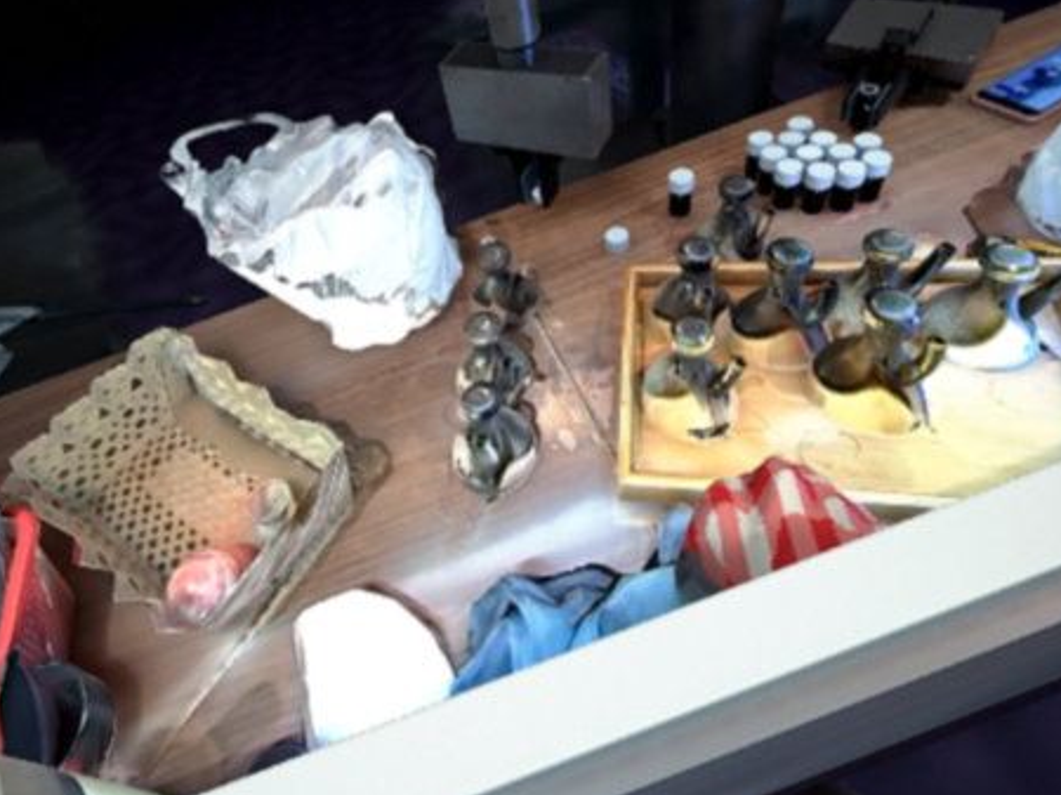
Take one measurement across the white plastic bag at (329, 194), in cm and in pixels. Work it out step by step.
True size ≈ 23.9 cm
Opposite edges: (264, 288), (388, 113)
Size in the image = sqrt((388 - 264)^2 + (288 - 113)^2) = 214 px
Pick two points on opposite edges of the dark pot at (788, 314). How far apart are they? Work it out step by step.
True size ≈ 7.1 cm
Opposite edges: (755, 290), (827, 327)
Size in the image = sqrt((827 - 755)^2 + (327 - 290)^2) = 81 px
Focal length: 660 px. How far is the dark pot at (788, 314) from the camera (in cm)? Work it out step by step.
Distance from the camera = focal length * true size / size in the image = 660 * 7.1 / 81 = 57.9 cm
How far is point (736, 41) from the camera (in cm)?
94.3
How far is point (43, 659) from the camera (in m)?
0.534
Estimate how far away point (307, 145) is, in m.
0.748
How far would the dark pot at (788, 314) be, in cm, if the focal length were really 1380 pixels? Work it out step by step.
Distance from the camera = focal length * true size / size in the image = 1380 * 7.1 / 81 = 121.0 cm
